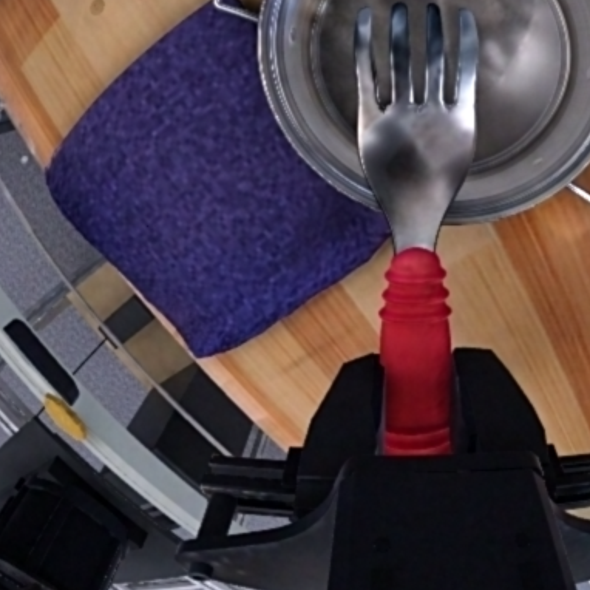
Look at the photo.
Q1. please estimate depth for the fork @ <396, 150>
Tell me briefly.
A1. Maybe 8.8cm.

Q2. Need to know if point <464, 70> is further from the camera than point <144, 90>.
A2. no

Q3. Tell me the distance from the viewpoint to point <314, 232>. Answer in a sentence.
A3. The camera is 15.0cm from point <314, 232>.

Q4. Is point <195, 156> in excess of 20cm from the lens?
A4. no

